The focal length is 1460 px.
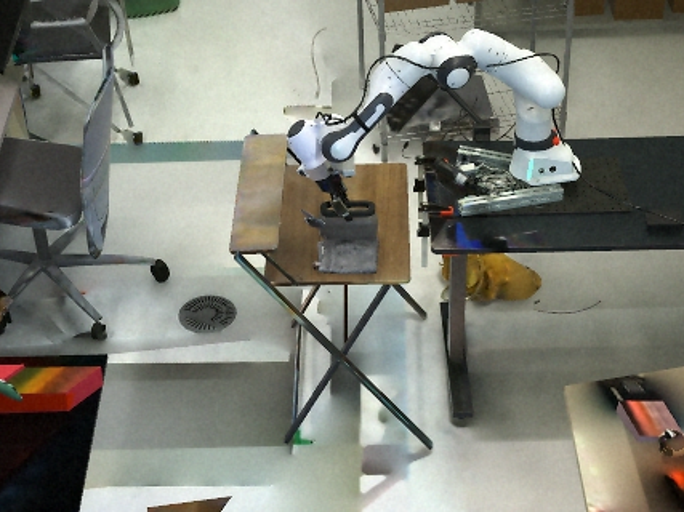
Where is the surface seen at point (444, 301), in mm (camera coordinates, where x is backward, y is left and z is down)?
(-5441, -382, 170)

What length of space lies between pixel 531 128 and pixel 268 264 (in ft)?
3.00

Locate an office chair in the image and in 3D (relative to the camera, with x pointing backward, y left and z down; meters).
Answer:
(53, 186), at (-5.220, 1.035, -0.250)

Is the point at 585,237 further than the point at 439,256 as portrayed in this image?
No

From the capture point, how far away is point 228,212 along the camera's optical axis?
19.448 feet

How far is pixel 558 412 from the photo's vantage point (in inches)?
195.57

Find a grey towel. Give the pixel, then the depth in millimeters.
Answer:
[338,252], 4508 millimeters

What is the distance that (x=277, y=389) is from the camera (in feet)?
16.73

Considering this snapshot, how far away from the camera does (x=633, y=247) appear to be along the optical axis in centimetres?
447.7

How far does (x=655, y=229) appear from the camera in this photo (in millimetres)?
4494

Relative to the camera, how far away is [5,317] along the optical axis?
211.25 inches

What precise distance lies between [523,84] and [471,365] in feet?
3.96

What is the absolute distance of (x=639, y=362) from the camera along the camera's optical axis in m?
5.15

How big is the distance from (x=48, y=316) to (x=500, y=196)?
1.86m

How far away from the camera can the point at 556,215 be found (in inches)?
180.98

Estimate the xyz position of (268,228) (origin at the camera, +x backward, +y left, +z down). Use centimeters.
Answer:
(-444.8, 22.5, -8.6)

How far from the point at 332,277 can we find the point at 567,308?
1.28m

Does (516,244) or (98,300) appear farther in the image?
(98,300)

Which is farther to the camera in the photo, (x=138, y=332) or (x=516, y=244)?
(x=138, y=332)
